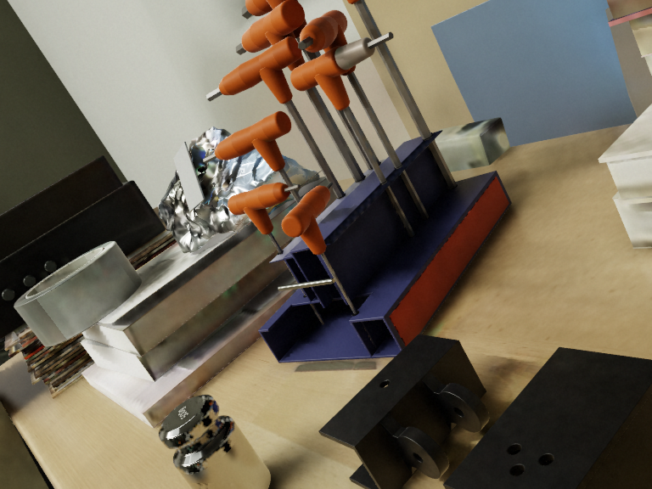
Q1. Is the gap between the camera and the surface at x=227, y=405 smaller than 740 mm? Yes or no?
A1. Yes

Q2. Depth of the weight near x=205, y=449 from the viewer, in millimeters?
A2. 330

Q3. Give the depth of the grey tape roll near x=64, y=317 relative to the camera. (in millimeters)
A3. 552

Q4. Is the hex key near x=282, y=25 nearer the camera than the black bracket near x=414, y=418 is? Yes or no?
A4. No

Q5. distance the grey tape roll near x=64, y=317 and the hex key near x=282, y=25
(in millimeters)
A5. 304

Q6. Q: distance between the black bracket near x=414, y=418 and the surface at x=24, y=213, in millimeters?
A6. 529

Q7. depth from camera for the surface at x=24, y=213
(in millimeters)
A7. 675

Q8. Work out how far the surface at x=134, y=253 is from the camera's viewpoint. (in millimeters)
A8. 745

